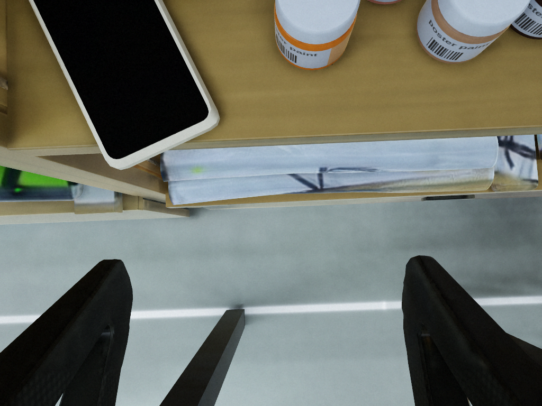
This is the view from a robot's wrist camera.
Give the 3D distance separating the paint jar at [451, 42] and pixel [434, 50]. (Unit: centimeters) Roughly 1.7 cm.
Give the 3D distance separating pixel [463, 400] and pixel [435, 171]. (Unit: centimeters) Roughly 53.6 cm.
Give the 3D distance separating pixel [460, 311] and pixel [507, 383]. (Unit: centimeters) Roughly 1.8 cm.
